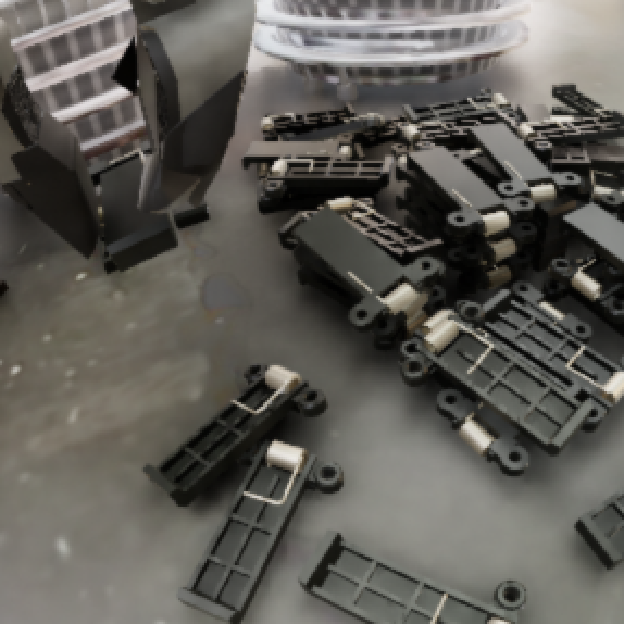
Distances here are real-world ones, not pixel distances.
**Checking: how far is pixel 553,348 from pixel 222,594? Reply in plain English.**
Roughly 11.1 cm.

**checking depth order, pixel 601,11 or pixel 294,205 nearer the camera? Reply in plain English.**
Pixel 294,205, it seems.

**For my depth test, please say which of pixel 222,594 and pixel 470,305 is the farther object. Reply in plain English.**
Pixel 470,305, by depth.

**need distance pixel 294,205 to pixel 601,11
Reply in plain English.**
Just about 47.3 cm.

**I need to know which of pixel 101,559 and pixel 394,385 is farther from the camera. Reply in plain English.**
Farther: pixel 394,385

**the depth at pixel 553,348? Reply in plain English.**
Close to 15.2 cm.

